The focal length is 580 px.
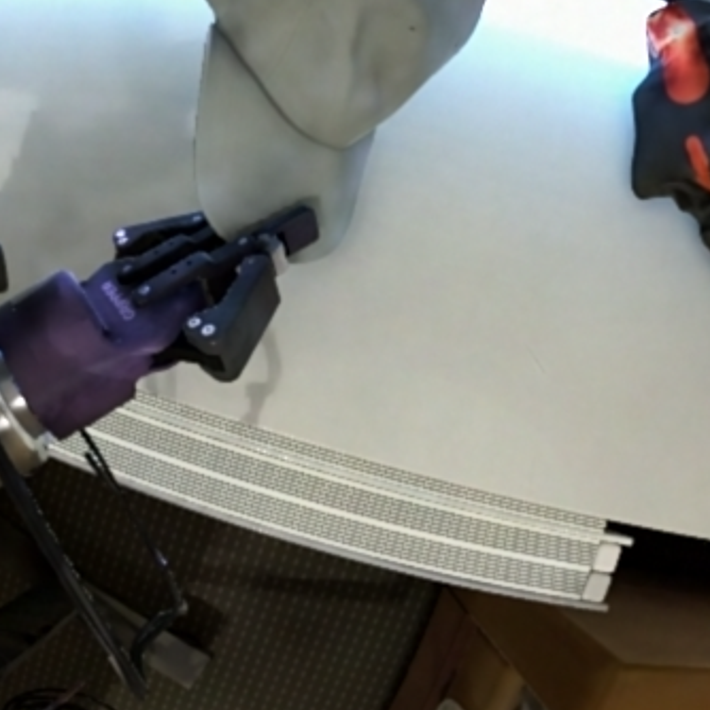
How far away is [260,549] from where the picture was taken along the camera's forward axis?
3.710ft

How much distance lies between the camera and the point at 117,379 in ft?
0.80

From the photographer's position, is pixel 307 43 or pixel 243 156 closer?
pixel 307 43

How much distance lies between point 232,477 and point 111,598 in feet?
2.17

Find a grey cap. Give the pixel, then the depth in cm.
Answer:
[330, 18], 21.2 cm

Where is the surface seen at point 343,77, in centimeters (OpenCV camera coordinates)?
(0.0, -12.4, 24.1)

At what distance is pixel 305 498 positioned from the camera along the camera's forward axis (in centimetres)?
55.1

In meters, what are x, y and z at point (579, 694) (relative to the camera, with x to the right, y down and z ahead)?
(0.262, 0.358, 0.526)

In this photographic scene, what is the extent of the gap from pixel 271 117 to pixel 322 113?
26 mm

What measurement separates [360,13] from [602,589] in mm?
606

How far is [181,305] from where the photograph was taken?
0.26 m

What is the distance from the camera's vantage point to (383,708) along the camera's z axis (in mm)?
1134

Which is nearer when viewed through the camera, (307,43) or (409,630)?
(307,43)

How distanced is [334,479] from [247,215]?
1.084ft

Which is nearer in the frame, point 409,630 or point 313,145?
point 313,145

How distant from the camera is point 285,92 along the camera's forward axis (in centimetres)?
25.6

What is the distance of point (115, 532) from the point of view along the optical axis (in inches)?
43.35

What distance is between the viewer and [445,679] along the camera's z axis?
89.0cm
